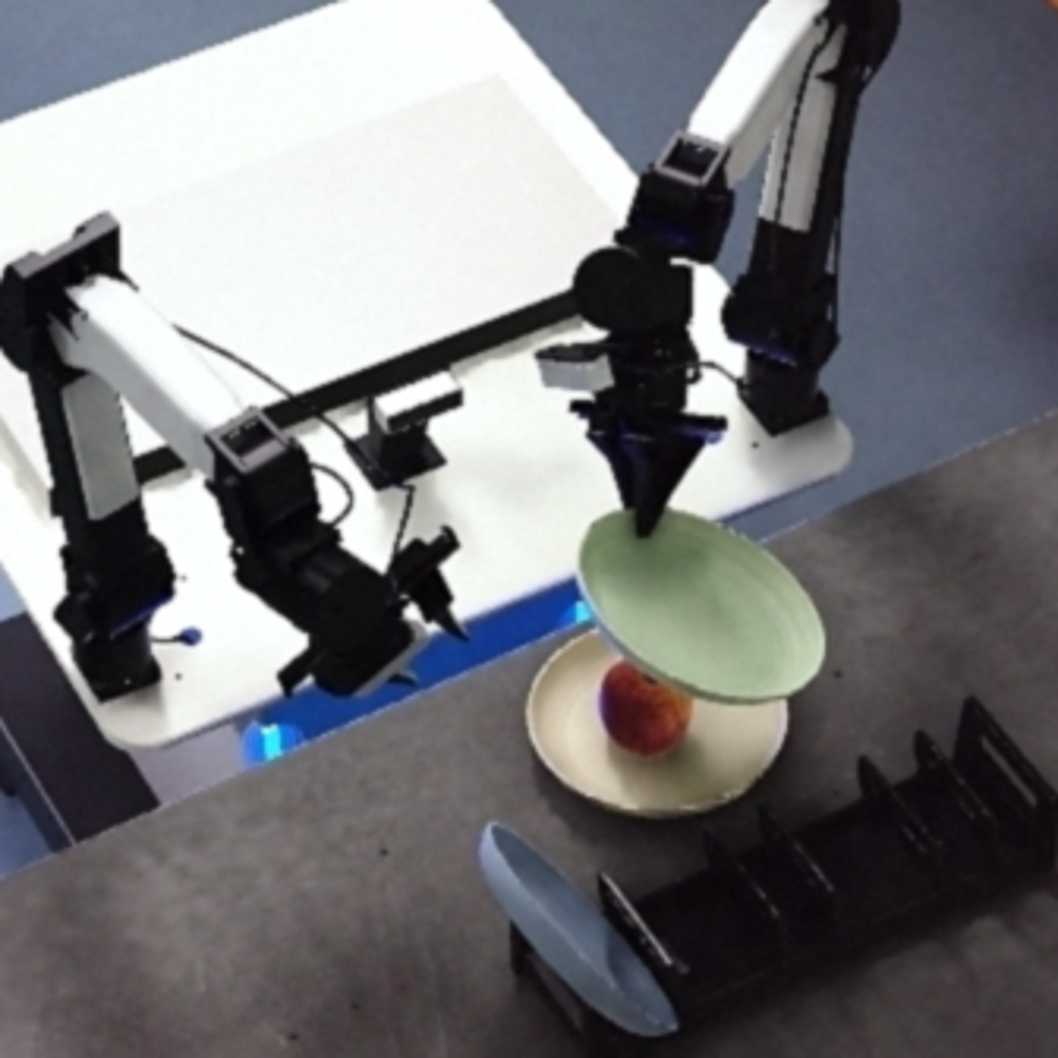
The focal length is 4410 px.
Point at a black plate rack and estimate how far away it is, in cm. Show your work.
Pixel: (791, 905)
Endpoints: (547, 1004), (1035, 770)
Size in pixels = √((1035 - 547)² + (1004 - 770)²) = 541 px
Physical size ≈ 40.4 cm
Depth = focal length · physical size / size in pixels = 4410 · 40.4 / 541 = 329.3 cm
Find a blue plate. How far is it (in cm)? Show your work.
Pixel: (593, 943)
Endpoints: (482, 834), (661, 1035)
Size in pixels = √((661 - 482)² + (1035 - 834)²) = 269 px
Physical size ≈ 18.8 cm
Depth = focal length · physical size / size in pixels = 4410 · 18.8 / 269 = 308.2 cm
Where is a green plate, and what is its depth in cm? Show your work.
Pixel: (703, 643)
Endpoints: (579, 548), (818, 667)
Size in pixels = √((818 - 579)² + (667 - 548)²) = 267 px
Physical size ≈ 19.4 cm
Depth = focal length · physical size / size in pixels = 4410 · 19.4 / 267 = 320.4 cm
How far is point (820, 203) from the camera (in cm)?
344.1
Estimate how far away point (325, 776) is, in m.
3.372
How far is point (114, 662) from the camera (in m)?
3.407
